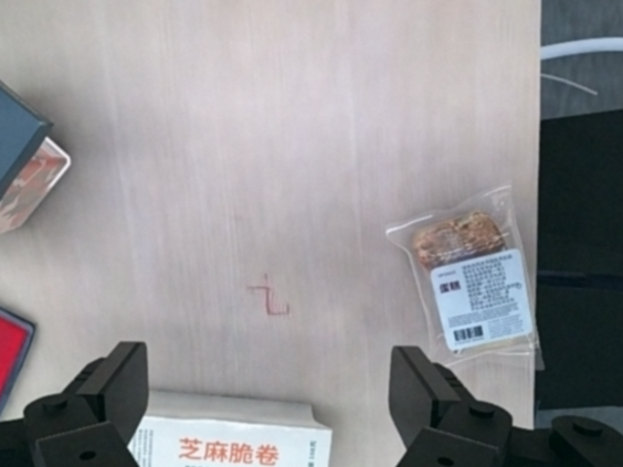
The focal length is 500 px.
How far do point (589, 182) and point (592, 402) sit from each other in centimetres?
72.6

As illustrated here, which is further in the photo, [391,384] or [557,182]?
[557,182]

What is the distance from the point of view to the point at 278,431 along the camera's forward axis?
395mm

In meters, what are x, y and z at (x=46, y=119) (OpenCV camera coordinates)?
(-0.152, -0.065, 0.280)

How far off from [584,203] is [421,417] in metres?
0.54

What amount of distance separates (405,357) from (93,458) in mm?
87

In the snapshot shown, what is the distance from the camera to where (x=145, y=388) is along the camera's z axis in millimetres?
141

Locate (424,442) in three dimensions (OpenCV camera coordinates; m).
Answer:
(0.019, 0.035, 0.083)

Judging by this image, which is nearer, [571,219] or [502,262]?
[502,262]

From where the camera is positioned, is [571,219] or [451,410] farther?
[571,219]

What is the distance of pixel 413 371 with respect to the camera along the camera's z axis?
12.7cm

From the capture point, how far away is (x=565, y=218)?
2.046 feet

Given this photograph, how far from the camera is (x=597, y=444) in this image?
0.312 feet

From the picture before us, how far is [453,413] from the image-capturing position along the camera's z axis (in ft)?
0.34

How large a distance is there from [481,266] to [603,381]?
35.45 inches

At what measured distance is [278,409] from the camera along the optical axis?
1.413 feet

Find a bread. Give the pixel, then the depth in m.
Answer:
(461,318), 0.391 m

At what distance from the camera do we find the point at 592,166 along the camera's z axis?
568 mm
